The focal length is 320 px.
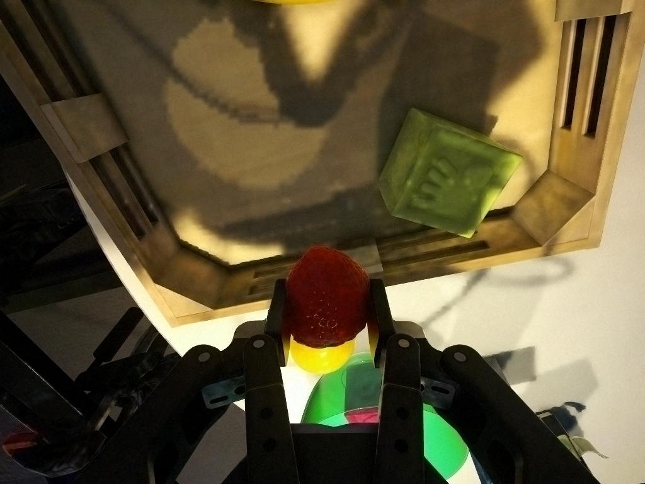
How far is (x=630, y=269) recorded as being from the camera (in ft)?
0.917

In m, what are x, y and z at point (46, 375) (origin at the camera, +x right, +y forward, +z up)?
(-0.261, 0.305, -0.127)

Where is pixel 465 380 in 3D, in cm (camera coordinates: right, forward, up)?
(4.7, 10.6, -4.6)

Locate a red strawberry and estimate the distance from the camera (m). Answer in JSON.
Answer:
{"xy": [311, 288], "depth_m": 0.141}

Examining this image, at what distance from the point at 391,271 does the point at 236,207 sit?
124 millimetres

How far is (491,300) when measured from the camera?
0.298 meters

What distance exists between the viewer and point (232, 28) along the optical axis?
0.186 meters

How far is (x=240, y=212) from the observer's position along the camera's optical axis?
0.806 ft

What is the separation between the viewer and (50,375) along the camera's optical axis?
30.8 centimetres

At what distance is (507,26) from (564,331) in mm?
282

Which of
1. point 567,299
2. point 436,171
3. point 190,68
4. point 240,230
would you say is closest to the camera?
point 436,171

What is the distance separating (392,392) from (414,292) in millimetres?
206

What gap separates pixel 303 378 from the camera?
0.354m

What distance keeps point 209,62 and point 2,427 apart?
1.324 ft

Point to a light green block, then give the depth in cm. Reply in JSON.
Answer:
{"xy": [450, 166], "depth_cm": 17.5}

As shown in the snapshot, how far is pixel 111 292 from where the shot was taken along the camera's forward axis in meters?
1.242

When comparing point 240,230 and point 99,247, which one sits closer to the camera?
point 240,230

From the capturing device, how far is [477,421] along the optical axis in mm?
116

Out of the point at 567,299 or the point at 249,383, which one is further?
the point at 567,299
